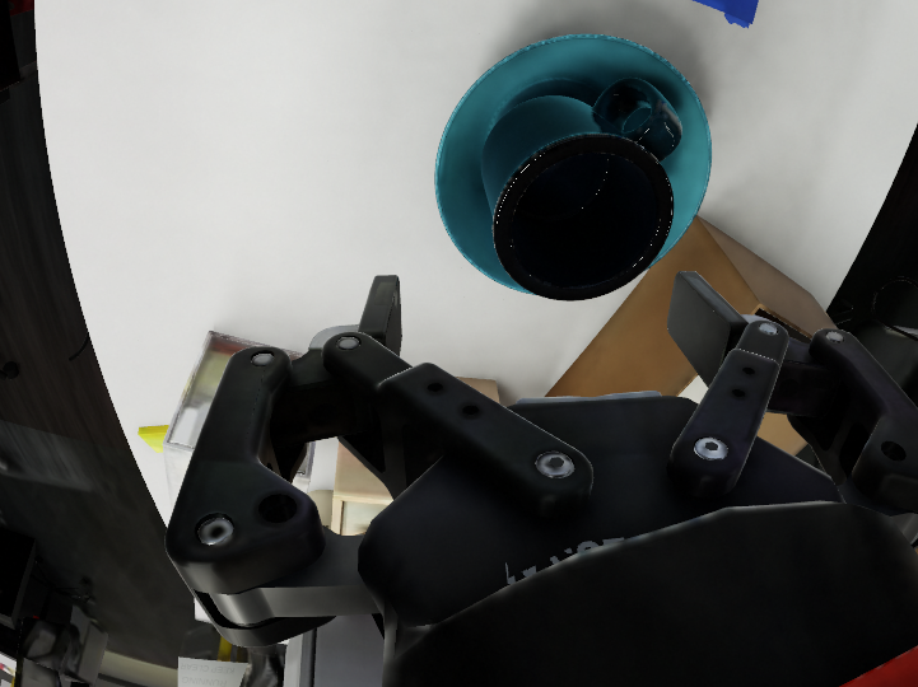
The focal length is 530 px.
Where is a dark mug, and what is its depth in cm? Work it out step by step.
Location: (551, 191)
Opposite edges: (570, 98), (609, 293)
Apparent size = sqrt((609 - 570)^2 + (293 - 98)^2) = 199 px
Actual size: about 12.2 cm
Distance from the camera = focal length * actual size / apparent size = 530 * 12.2 / 199 = 32.5 cm
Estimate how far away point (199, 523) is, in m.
0.067
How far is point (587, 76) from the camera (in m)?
0.331
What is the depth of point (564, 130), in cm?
27.0
